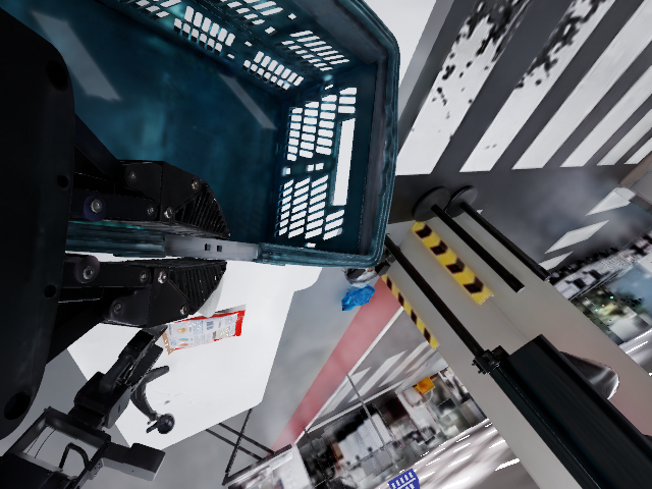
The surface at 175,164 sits 30.5 centimeters from the camera.
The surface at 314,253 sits 22.8 centimeters from the camera.
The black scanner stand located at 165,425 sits 95.1 centimeters from the camera.
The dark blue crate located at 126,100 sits 27.5 centimeters from the camera.
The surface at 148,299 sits 12.6 centimeters from the camera.
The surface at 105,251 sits 13.5 centimeters from the camera.
